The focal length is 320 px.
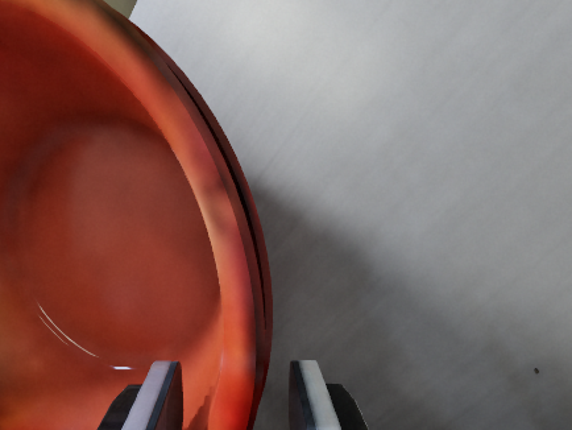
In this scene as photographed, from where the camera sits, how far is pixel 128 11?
1.071m

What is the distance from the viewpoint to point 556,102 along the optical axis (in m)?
0.102

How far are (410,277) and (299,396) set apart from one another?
62mm

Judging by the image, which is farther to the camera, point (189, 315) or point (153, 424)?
point (189, 315)

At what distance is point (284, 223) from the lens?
0.398 feet

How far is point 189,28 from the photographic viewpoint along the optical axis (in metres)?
0.117

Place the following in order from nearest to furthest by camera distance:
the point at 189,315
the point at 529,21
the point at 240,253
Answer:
the point at 240,253 → the point at 529,21 → the point at 189,315

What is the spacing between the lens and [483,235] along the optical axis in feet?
0.361

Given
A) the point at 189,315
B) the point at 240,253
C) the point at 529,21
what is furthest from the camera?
the point at 189,315

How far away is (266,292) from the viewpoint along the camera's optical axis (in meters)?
0.068

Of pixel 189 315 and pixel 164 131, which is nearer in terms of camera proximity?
pixel 164 131

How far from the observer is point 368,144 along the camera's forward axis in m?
0.112

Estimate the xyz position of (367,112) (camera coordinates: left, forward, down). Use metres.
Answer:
(-0.025, 0.111, -0.033)

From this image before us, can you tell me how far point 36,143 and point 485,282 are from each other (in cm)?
17.2

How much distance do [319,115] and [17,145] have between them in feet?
0.385

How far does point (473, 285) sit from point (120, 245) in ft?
0.417

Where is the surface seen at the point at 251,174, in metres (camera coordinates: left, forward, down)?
(0.014, 0.121, -0.015)

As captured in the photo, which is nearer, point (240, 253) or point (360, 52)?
point (240, 253)

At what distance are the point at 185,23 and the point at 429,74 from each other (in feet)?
0.281

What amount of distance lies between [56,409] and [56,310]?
4.1 cm

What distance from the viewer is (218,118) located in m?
0.120

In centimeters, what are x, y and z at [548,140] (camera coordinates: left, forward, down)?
(-7.4, 10.3, -2.1)

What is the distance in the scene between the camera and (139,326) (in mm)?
126
